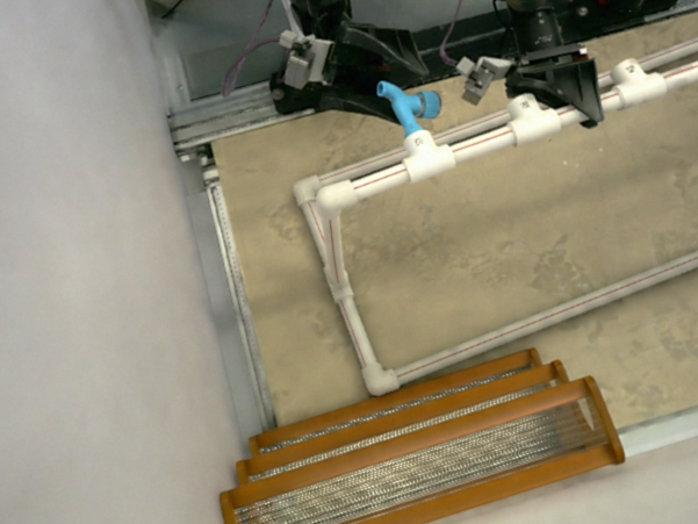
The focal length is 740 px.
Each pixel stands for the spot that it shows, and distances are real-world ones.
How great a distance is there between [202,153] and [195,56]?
20.3 cm

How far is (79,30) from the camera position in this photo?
2.885 ft

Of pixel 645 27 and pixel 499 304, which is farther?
pixel 645 27

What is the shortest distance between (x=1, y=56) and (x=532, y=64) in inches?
25.72

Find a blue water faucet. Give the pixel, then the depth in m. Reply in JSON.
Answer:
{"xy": [418, 102], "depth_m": 0.993}

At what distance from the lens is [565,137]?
4.493 ft

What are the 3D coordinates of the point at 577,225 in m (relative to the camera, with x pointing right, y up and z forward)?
(0.408, 0.064, 1.318)

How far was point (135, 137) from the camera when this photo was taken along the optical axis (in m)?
1.044

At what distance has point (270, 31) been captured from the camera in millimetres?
1458

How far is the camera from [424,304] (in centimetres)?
128.9

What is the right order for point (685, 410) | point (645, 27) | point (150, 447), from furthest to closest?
point (645, 27) → point (685, 410) → point (150, 447)

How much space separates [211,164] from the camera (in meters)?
1.408

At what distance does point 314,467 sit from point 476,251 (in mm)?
533

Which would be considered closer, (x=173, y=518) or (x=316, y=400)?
(x=173, y=518)

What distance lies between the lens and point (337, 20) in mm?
1042

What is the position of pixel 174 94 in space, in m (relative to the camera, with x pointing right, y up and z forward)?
(-0.339, 0.325, 1.426)

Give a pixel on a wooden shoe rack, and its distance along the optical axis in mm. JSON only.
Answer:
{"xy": [351, 479], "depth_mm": 943}

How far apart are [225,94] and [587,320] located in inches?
27.93

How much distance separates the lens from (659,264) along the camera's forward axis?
1.290 metres
